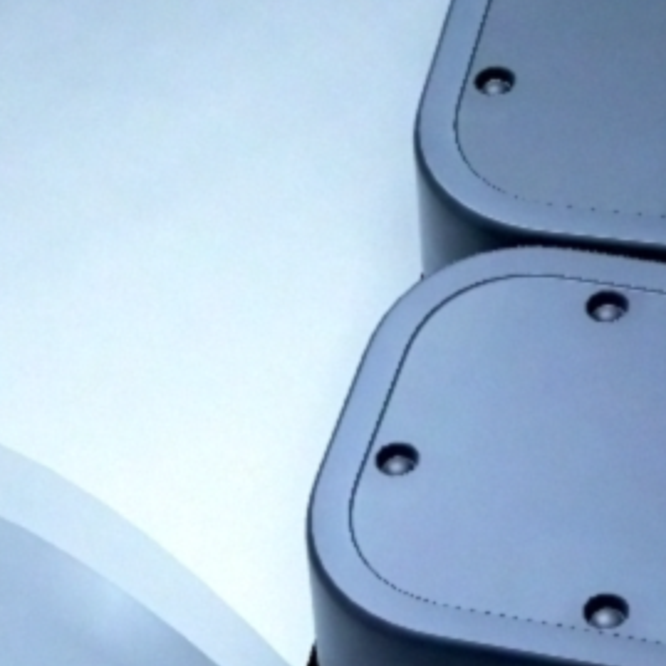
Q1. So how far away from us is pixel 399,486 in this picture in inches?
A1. 18 in

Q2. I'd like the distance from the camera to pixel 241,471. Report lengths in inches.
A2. 19 in

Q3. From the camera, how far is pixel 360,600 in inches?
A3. 18 in

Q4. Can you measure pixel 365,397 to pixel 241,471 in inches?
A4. 1 in

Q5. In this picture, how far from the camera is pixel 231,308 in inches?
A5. 20 in

